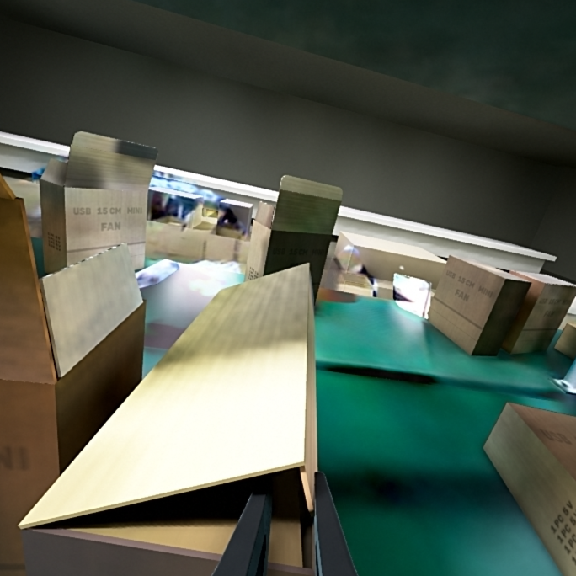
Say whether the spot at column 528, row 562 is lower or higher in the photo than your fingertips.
Lower.
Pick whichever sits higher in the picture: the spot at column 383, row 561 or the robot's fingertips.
The robot's fingertips.
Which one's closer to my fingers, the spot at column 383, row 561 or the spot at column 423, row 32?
The spot at column 383, row 561.
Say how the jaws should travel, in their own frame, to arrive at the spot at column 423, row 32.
141 mm right, then 275 mm up, then 305 mm forward.
